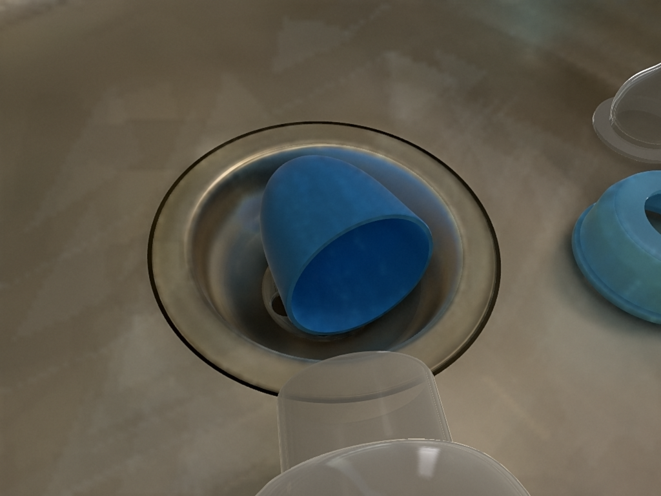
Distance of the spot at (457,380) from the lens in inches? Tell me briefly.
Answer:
Its depth is about 5.6 inches.
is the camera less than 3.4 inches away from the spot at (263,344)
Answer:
no
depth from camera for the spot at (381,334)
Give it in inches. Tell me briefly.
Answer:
I'd estimate 7.2 inches.
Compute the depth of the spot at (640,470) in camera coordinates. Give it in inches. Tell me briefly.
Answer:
It's about 5.1 inches away.
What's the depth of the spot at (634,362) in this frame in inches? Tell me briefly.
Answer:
Depth: 5.8 inches.
